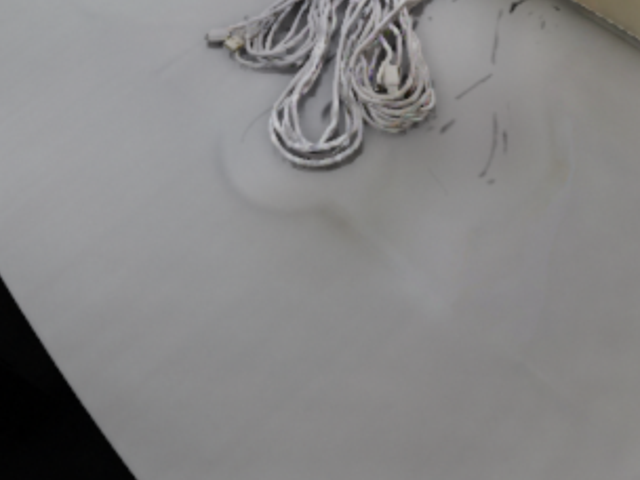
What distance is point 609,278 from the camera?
0.325 m

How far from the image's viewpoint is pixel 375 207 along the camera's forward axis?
0.363m

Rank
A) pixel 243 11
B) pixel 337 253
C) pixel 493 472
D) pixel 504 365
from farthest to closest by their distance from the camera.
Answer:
pixel 243 11
pixel 337 253
pixel 504 365
pixel 493 472

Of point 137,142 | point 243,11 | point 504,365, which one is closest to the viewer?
point 504,365

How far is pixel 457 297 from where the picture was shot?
330mm

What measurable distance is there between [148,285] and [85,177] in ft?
0.318

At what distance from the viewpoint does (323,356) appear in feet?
1.056

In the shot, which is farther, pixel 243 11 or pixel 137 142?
pixel 243 11

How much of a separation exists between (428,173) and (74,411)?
66.6cm

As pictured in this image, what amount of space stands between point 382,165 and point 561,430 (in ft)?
0.603

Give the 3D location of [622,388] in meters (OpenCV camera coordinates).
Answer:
(0.155, 0.079, 0.295)

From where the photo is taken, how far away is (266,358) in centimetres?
32.4

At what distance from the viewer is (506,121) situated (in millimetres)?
384

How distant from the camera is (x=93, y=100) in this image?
0.429m

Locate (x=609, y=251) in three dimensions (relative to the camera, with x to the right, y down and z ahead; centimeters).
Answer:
(16.3, 1.0, 33.3)

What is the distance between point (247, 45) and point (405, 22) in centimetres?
11.2

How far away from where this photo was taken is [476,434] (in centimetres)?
29.4

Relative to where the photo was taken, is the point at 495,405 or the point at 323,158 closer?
the point at 495,405

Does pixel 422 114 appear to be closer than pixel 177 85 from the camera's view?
Yes

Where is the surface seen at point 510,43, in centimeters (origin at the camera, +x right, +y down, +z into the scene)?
(13.7, -13.4, 41.6)

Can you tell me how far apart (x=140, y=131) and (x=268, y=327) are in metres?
0.170

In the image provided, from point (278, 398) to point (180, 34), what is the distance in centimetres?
28.8

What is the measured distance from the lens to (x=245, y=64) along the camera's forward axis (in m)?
0.424
